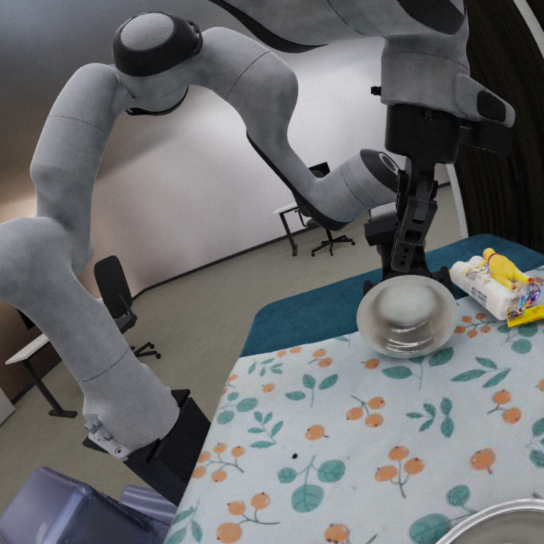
Measured from the camera, is point (445, 387) farther than the steel bowl at (404, 320)? Yes or no?
Answer: no
Measured from the camera, is point (151, 59) farther than point (412, 6)? Yes or no?
Answer: yes
Measured from the camera, is the yellow rubber chicken at (502, 270) farther than point (149, 48)? Yes or no?
Answer: yes
Measured from the camera, is point (307, 532) farther than point (369, 469)? Yes or no?
Answer: no
i need the depth for point (426, 171)
(in inches) Digits only.
Answer: 7.6
